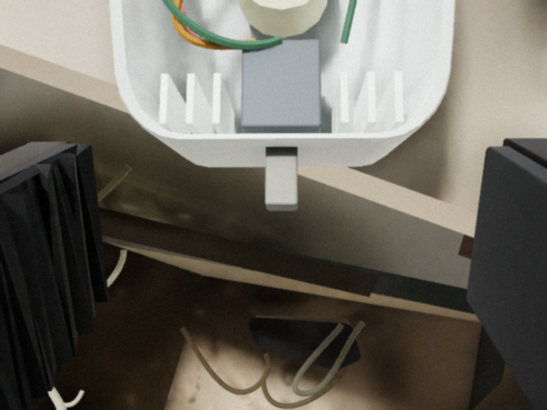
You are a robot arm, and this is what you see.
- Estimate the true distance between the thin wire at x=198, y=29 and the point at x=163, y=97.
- About 1.1 cm
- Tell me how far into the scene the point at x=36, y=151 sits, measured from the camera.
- About 7.4 cm
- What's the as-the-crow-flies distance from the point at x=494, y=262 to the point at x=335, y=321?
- About 37.0 cm
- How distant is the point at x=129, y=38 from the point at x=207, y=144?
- About 1.9 cm
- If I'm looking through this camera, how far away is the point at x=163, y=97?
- About 7.5 cm
